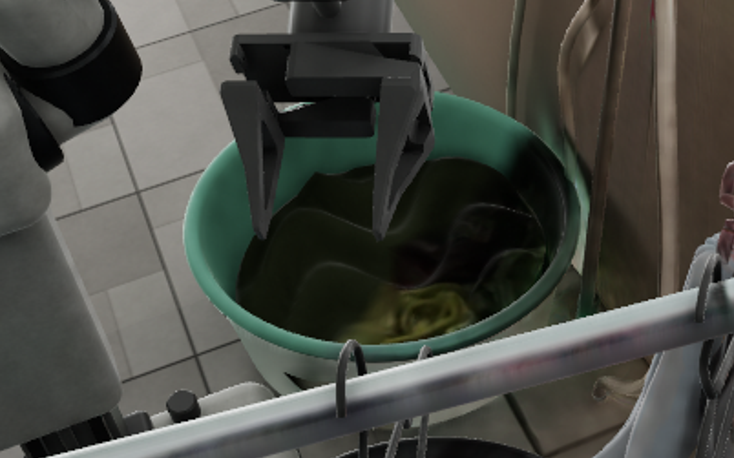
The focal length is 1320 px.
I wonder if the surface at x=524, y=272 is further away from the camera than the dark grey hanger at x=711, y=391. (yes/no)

yes

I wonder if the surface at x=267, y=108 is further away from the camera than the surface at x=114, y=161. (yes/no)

no

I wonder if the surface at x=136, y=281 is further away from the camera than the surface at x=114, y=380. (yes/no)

yes

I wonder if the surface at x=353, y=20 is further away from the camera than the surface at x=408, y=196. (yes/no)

no

